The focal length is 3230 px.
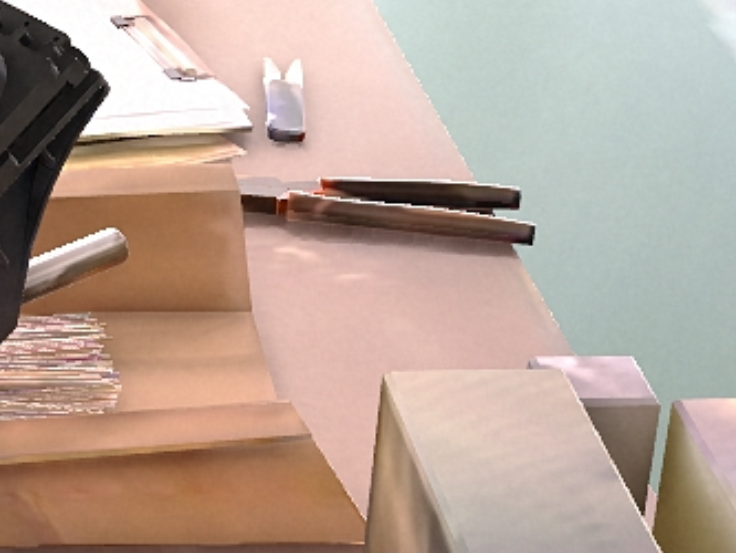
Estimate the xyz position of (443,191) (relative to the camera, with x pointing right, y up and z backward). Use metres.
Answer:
(0.039, 0.045, -1.695)

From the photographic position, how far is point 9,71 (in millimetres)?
1270

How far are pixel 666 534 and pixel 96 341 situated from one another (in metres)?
0.857

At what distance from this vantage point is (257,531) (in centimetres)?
137.7

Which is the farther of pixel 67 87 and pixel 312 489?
pixel 312 489

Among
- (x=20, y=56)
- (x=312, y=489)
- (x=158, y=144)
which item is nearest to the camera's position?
(x=20, y=56)

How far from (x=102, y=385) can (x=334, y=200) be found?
0.254 metres

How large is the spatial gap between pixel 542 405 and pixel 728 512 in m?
0.042

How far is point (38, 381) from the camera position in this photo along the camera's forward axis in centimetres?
143.7

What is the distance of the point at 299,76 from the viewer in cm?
182.9

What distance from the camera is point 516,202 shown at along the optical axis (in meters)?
1.702

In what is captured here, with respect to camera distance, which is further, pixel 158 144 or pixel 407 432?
pixel 158 144

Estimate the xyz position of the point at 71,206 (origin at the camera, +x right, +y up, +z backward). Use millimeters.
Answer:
(-140, 33, -1528)

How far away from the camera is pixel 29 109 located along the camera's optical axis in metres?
1.261

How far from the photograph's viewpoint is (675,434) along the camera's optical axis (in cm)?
64.9

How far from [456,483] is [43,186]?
0.717m

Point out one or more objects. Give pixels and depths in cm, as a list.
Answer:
- pliers (339, 200): 166.8 cm

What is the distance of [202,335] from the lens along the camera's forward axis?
1543 mm
